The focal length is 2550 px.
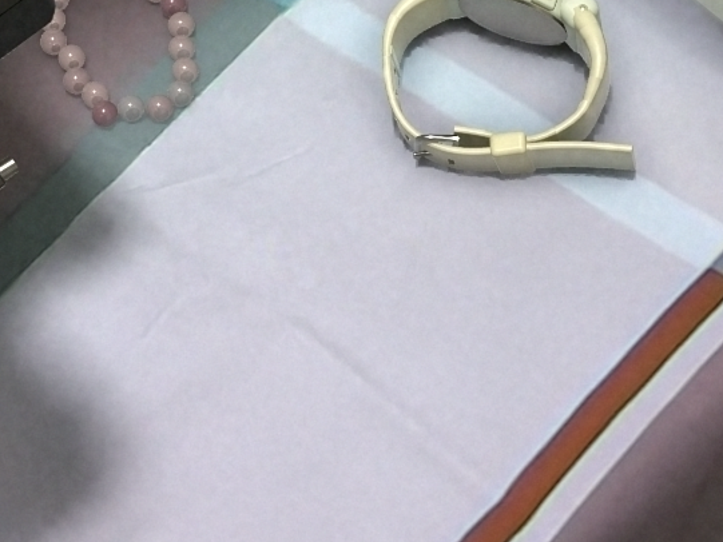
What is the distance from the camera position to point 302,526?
0.676 metres

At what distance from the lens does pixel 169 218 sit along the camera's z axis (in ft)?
2.374

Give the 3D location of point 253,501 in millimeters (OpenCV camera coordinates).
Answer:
(-29, 61, 681)

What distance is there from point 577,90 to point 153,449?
16.0 centimetres

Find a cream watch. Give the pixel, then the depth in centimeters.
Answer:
(543, 10), 71.2 centimeters

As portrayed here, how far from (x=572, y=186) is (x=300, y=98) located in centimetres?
8.4

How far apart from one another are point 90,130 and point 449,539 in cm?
16.5

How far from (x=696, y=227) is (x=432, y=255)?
0.073 metres

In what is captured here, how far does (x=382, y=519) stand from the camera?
0.675m

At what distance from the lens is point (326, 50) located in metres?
0.745

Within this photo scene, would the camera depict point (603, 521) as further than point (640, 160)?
No

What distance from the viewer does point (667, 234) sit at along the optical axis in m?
0.709

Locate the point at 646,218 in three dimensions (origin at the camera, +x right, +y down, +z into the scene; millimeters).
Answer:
(78, -15, 712)

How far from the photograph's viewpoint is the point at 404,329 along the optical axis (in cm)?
70.1

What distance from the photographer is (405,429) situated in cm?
68.7

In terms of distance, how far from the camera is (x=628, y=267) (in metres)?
0.705

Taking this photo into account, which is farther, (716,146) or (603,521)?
(716,146)
